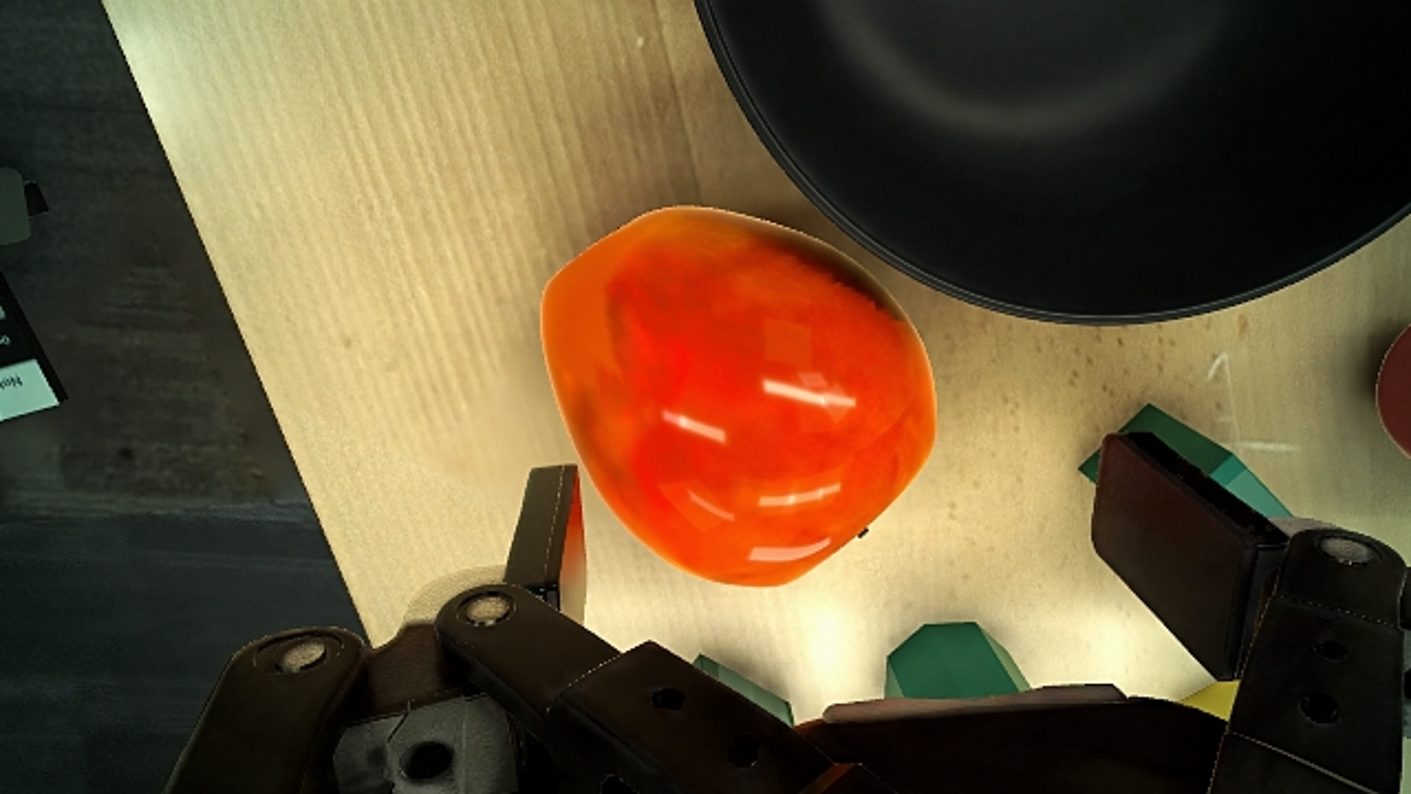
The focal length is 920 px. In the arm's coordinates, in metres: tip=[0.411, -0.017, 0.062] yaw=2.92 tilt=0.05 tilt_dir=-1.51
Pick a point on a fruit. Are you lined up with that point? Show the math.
Fruit: pixel (744, 331)
Where the gripper would land: (814, 455)
Error right in the picture ≈ -0.012 m
Error up in the picture ≈ 0.021 m
Picture right, in the arm's axes = (cos(yaw), sin(yaw)) = (cos(2.92), sin(2.92)) = (-0.976, 0.220)
Picture up, in the arm's axes = (-sin(yaw), cos(yaw)) = (-0.220, -0.976)
Move = error right · picture right + error up · picture up = -0.012 · (-0.976, 0.220) + 0.021 · (-0.220, -0.976) = (0.007, -0.023) m
Goal = tip + move = (0.411, -0.017) + (0.007, -0.023) = (0.418, -0.040) m
Length of the move = √(0.007² + (-0.023)²) = 0.024 m
Lined up (within 0.02 m)? 0.024 ≥ 0.02, so no
